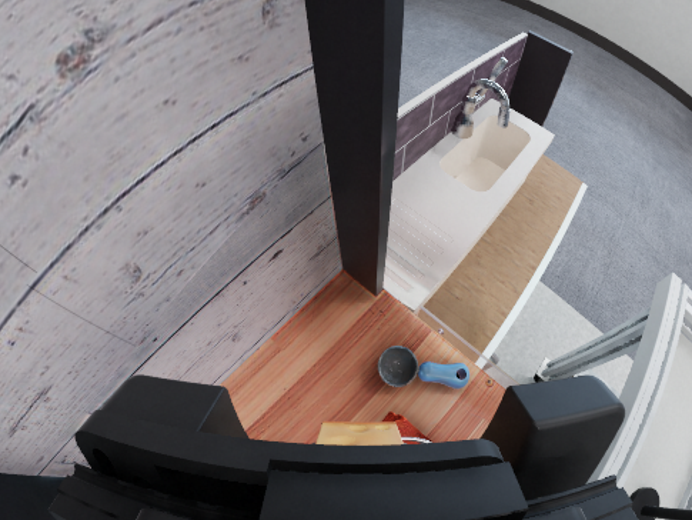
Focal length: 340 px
**Question:** Find the difference in distance from the camera, the point at (524, 243) versus the scoop near (398, 365). Measure in inches. Just the number.
**Answer:** 7.5

**Question:** please estimate depth for the point at (488, 352)
Measure in inches. Just the number.
**Answer:** 16.4

**Question:** So how much further back is the point at (16, 419) than the point at (67, 45), then, in inches? Just the number.
**Answer:** 2.0

